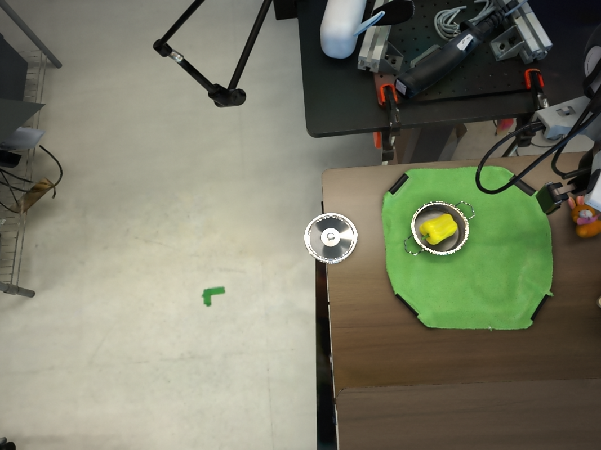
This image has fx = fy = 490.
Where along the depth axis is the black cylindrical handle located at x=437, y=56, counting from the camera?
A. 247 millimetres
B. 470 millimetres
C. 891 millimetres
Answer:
C
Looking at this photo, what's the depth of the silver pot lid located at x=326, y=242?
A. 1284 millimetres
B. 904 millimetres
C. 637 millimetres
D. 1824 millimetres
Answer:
B
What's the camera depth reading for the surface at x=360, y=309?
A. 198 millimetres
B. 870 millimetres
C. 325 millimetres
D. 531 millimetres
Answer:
B
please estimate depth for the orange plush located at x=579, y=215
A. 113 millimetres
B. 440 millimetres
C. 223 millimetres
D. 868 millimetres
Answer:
D
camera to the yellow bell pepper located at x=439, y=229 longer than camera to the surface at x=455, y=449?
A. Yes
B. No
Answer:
A
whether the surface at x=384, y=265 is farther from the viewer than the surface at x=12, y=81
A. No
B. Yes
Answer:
A
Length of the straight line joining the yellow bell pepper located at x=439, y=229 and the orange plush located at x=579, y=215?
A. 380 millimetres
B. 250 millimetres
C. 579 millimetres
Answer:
B
